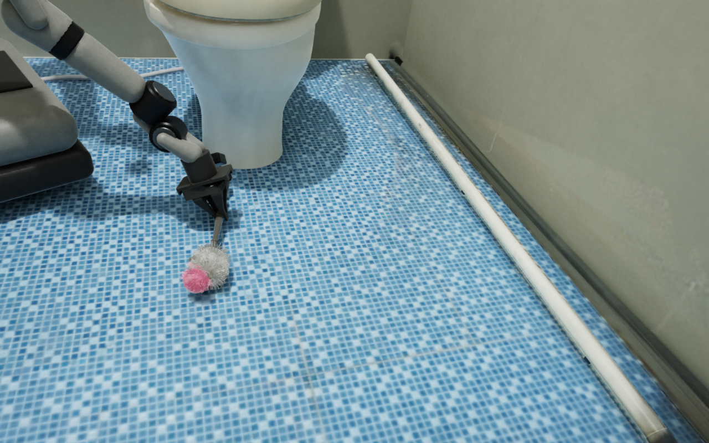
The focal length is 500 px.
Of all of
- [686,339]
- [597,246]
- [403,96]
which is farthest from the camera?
[403,96]

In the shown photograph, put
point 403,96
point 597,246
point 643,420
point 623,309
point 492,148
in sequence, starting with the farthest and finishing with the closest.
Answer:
point 403,96, point 492,148, point 597,246, point 623,309, point 643,420

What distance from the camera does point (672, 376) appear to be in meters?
0.86

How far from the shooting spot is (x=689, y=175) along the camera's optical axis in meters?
0.83

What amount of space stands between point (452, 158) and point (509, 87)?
9.09 inches

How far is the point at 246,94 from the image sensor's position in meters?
1.03

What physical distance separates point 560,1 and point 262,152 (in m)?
0.74

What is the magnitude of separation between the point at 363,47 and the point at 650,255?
1.25 meters

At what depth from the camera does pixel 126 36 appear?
1.58 metres

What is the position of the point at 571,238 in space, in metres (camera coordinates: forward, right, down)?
(1.114, 0.481, 0.037)

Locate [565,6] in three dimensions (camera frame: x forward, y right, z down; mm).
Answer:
(1068, 449, -456)

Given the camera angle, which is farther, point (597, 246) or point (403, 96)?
point (403, 96)

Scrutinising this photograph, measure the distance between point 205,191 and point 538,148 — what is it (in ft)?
2.52

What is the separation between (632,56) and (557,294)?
457mm

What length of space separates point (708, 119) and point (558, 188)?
370 millimetres

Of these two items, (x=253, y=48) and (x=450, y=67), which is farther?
(x=450, y=67)

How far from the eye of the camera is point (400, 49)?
1.88 metres

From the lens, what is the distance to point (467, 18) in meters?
1.44

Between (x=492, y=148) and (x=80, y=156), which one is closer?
(x=80, y=156)

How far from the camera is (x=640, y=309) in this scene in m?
0.95

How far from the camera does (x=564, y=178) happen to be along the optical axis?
1119mm

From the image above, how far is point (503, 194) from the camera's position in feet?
4.12

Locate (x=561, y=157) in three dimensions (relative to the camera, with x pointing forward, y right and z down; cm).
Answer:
(112.2, 46.2, -14.3)
